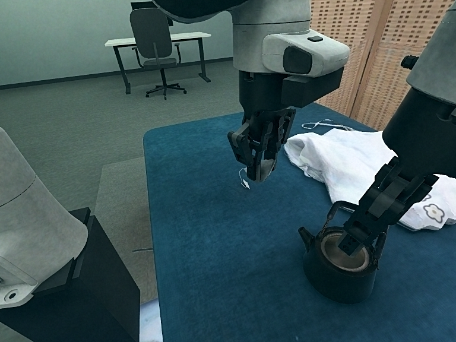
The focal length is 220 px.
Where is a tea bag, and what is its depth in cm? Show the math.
Pixel: (268, 165)
Edge pixels: (259, 182), (268, 159)
Size in pixels = √((268 - 259)² + (182 - 159)²) = 25 px
True size ≈ 4.1 cm
Depth = focal length × true size / size in pixels = 220 × 4.1 / 25 = 36.1 cm
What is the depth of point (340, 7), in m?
0.942
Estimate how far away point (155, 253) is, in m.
0.377
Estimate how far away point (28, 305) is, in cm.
35.4
